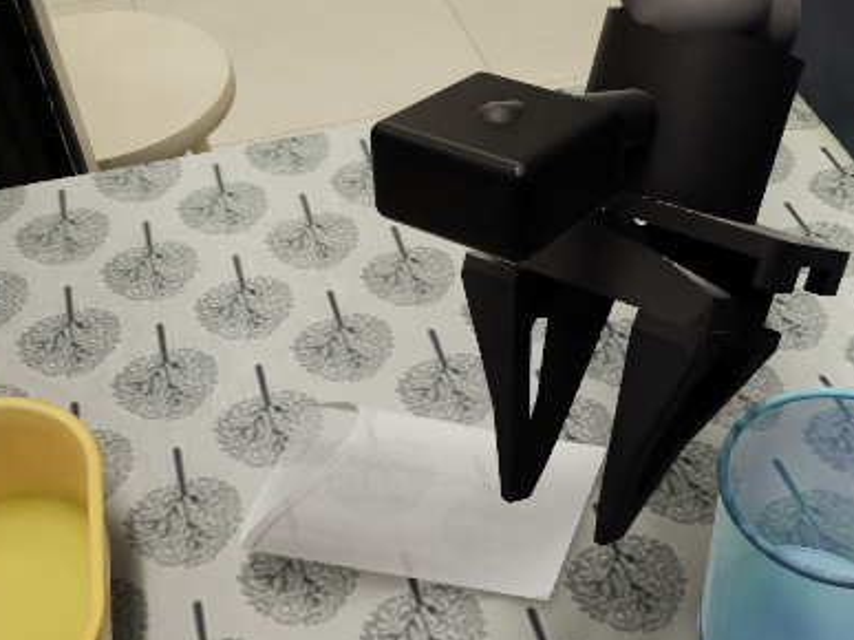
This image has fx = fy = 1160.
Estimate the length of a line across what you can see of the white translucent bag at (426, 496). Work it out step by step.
Physical size ≈ 14.3 cm
Endpoints: (271, 470), (577, 522)
Size in the image = √((577 - 271)² + (522 - 470)²) = 310 px
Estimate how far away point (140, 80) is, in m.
1.277
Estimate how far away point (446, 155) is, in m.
0.237
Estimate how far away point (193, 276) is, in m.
0.628
